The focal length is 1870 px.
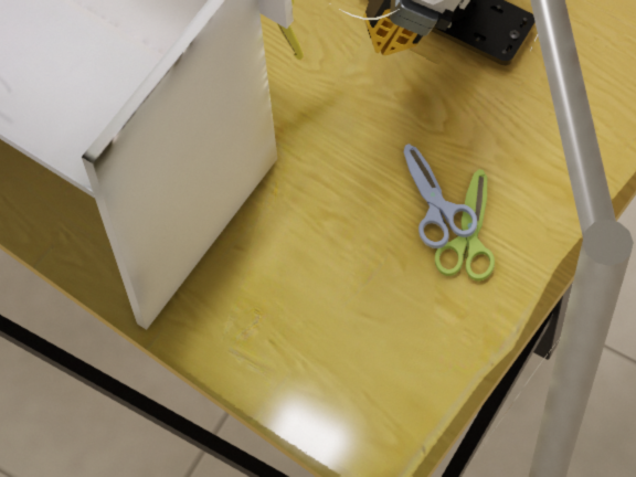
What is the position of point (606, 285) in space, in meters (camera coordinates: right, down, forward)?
(0.127, 0.021, 0.821)

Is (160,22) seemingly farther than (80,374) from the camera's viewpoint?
No

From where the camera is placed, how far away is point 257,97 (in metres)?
1.89

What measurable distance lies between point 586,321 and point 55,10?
1007 millimetres

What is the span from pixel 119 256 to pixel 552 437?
851 mm

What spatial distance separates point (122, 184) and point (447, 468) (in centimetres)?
92.7

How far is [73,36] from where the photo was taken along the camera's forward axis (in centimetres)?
175.0

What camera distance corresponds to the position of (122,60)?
1.74 metres

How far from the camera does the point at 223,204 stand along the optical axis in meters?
1.97

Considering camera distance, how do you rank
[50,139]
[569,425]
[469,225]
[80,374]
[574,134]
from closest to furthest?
[574,134]
[569,425]
[50,139]
[469,225]
[80,374]

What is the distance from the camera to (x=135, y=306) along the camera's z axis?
1921mm

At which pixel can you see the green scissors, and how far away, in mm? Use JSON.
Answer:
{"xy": [479, 197], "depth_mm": 2017}

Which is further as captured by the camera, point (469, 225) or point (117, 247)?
point (469, 225)

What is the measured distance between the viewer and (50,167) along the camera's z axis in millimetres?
1700

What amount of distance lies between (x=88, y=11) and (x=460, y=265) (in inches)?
19.43

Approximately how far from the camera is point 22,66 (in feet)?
5.71

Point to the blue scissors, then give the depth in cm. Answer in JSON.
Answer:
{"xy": [426, 175], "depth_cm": 202.7}

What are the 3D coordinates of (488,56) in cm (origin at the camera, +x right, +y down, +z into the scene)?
(19.0, -20.2, 208.0)

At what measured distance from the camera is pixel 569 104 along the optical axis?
2.750 ft
